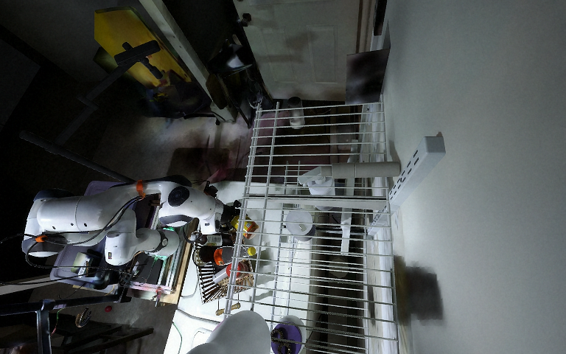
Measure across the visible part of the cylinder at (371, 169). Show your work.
True span ≈ 14.6 cm
Edge pixels: (320, 171), (400, 168)
Span in pixels = √((400 - 320)² + (171 - 168)²) = 80 px
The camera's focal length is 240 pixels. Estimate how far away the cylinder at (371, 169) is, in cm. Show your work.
Distance = focal length · true span / span in pixels = 240 · 14.6 / 80 = 43.8 cm
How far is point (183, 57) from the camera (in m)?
1.903
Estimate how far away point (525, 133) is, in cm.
14.8
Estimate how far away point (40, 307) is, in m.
0.988
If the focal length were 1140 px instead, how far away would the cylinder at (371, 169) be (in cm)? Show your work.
Distance = focal length · true span / span in pixels = 1140 · 14.6 / 80 = 208.1 cm
